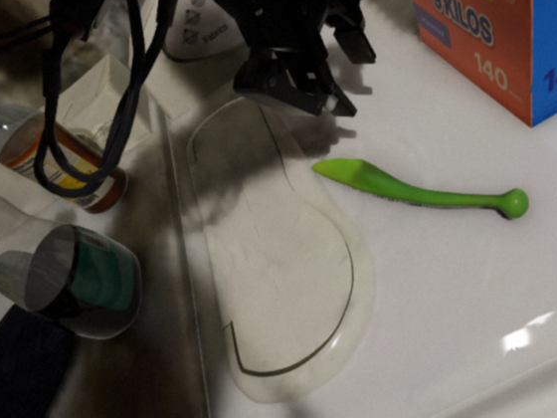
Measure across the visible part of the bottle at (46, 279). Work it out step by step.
Physical size: about 7.9 cm
Opposite edges: (33, 314), (68, 223)
Size in the image = sqrt((68 - 33)^2 + (314 - 223)^2) = 97 px
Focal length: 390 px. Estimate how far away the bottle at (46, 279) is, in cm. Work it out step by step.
Distance = focal length * physical size / size in the image = 390 * 7.9 / 97 = 31.8 cm
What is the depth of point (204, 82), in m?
0.509
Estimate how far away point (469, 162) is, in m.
0.294
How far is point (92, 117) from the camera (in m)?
0.519
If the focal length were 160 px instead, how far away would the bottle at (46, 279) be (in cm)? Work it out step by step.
Distance = focal length * physical size / size in the image = 160 * 7.9 / 97 = 13.0 cm
